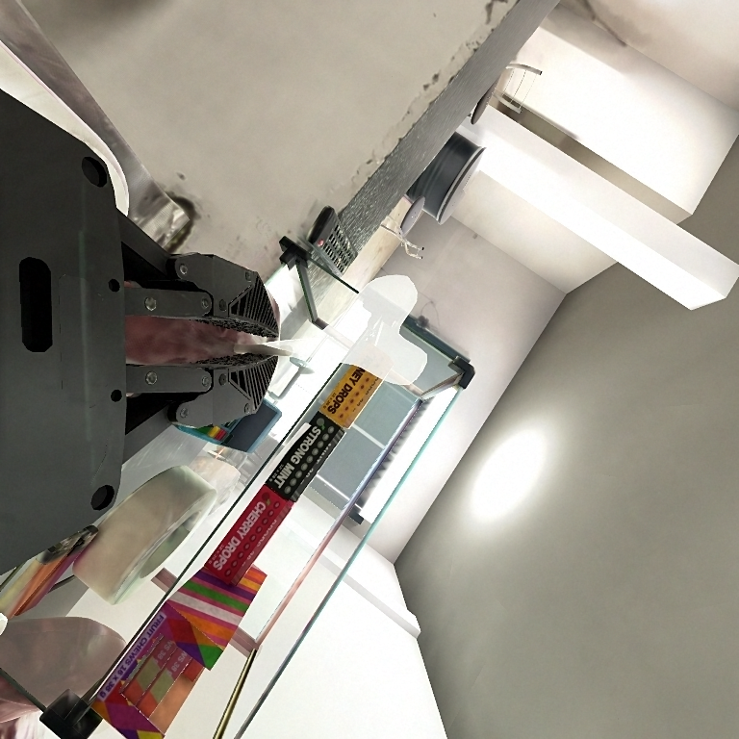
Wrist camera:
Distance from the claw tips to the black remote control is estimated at 9.4 inches.
